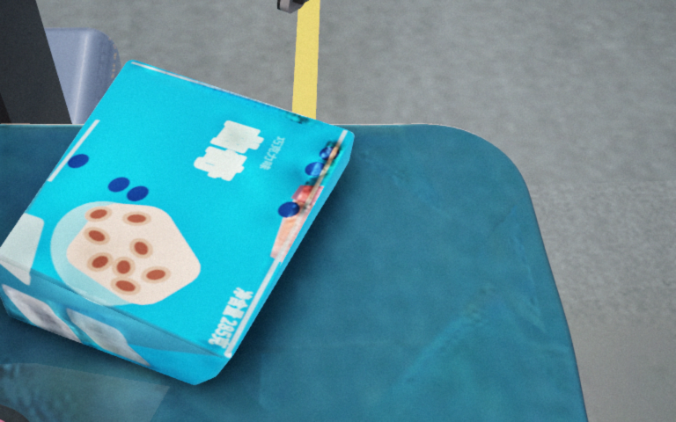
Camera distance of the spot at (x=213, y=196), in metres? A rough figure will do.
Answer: 0.46 metres
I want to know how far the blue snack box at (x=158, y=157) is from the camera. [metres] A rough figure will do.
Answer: 0.47 metres
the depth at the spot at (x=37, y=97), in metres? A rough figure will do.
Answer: 0.81 metres
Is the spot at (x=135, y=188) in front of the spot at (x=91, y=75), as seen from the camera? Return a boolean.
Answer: true
